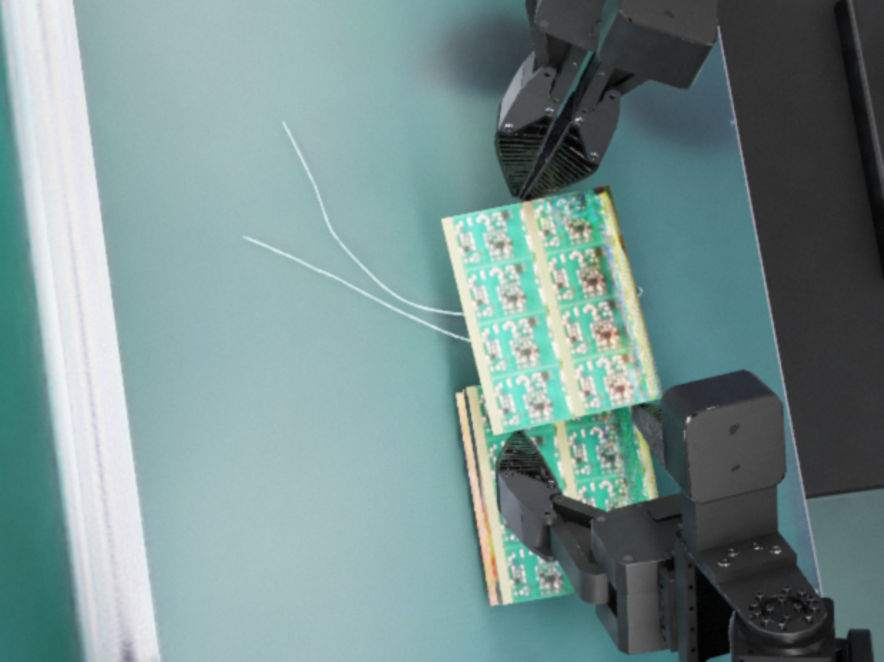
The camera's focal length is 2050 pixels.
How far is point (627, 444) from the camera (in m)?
1.154
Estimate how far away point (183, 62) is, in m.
1.201
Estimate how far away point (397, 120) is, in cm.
121.3
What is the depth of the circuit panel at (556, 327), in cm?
113.2
